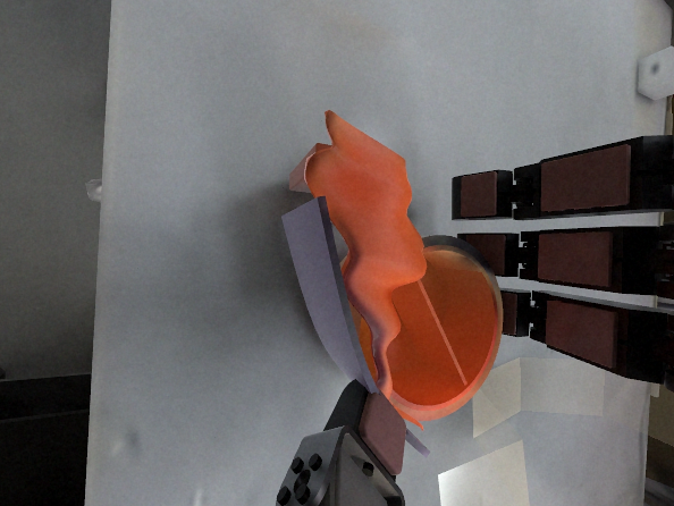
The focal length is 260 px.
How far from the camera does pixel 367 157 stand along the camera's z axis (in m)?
0.10

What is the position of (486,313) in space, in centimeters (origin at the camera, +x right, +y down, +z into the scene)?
(8.5, 3.4, 14.8)

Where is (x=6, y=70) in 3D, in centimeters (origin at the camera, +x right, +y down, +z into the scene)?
(-83.3, -46.3, 65.8)

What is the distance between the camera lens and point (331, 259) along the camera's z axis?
91 mm

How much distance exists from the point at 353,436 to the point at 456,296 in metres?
0.11

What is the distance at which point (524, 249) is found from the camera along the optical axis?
5.92 inches

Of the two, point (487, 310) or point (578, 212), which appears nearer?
point (578, 212)

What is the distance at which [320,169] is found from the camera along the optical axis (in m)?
0.09

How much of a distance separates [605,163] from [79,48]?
44.91 inches

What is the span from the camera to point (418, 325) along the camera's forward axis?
0.483 ft

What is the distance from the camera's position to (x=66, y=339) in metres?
0.73

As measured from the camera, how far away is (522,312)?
0.497 feet

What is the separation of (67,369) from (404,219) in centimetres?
105.1

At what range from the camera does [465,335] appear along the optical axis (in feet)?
0.52

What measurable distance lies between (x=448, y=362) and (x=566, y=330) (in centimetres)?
5.8

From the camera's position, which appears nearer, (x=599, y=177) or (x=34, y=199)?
(x=599, y=177)

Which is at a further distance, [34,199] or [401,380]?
[34,199]

